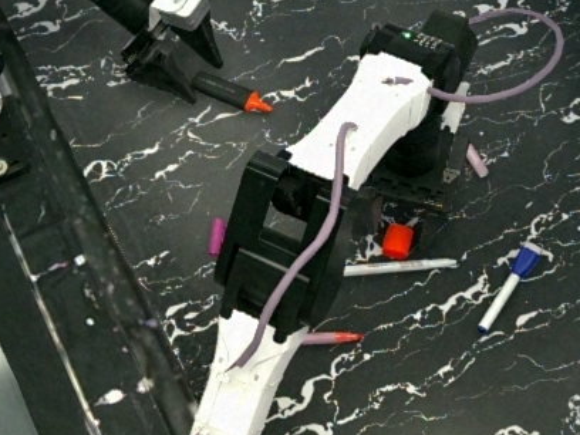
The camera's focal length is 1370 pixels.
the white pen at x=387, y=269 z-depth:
1.45m
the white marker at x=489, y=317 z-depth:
1.41m
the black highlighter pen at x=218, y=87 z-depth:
1.56m
